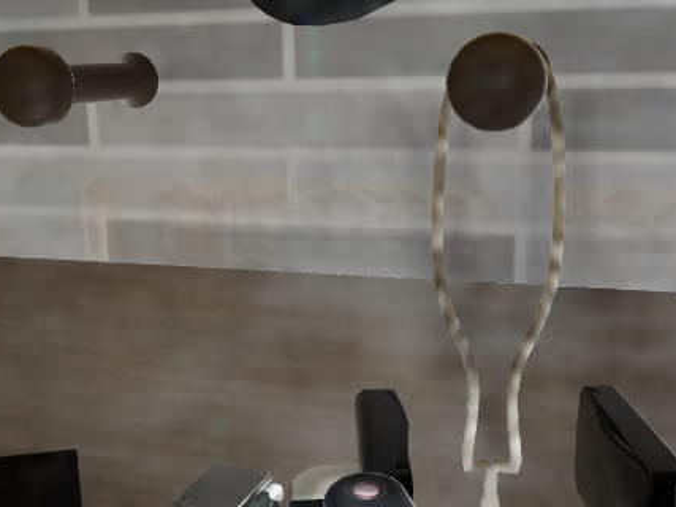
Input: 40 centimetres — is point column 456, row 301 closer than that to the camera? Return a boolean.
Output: true
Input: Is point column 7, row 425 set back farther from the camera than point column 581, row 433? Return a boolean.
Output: true
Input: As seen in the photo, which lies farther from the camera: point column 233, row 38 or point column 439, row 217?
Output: point column 233, row 38
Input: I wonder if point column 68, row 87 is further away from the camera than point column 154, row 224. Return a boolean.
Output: false
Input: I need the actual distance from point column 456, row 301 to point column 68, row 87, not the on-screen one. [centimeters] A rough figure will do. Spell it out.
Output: eleven centimetres
